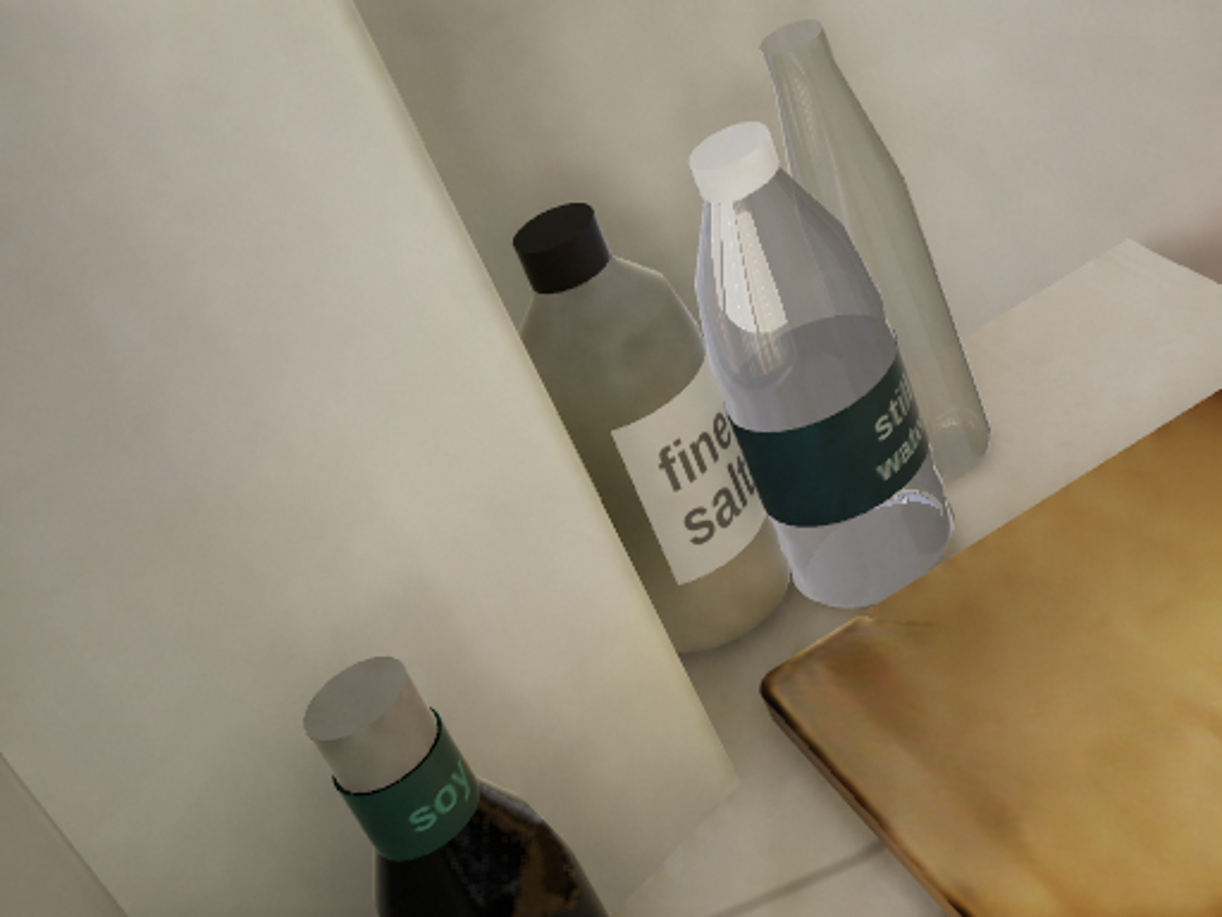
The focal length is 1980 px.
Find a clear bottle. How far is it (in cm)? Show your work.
Pixel: (858, 474)
Edge pixels: (730, 420), (904, 356)
Span in the image = √((904 − 730)² + (420 − 356)²) = 185 px
True span ≈ 8.0 cm
Distance from the camera = focal length × true span ÷ span in the image = 1980 × 8.0 ÷ 185 = 85.6 cm
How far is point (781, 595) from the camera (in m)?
0.920
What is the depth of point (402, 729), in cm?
63.0
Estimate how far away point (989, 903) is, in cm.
71.0
